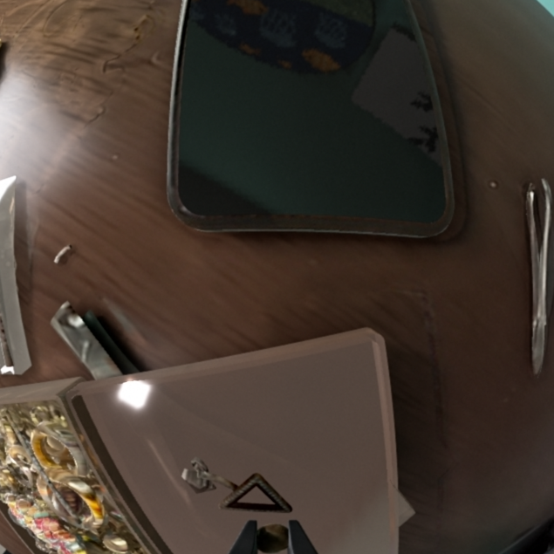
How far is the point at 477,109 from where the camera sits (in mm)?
84

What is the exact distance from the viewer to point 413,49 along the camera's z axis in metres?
0.075

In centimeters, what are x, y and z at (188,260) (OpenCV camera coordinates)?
(-2.5, -0.5, 8.6)

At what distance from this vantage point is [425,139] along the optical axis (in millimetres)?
77

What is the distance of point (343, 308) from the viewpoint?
88 mm

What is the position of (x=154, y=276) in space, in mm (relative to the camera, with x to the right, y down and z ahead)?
(-36, -1, 86)

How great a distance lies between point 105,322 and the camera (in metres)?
0.087

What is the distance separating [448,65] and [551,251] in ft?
0.263

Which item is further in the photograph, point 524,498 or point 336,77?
point 524,498

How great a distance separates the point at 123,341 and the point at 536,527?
0.848 ft

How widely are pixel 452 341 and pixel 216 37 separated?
121mm

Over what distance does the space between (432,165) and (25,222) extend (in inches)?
5.26

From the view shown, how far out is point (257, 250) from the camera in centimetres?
8.6

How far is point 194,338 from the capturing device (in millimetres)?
87

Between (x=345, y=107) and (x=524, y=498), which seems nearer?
(x=345, y=107)

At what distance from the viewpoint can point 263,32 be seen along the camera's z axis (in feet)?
0.242

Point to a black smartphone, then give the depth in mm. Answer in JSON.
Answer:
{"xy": [288, 101], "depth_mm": 75}
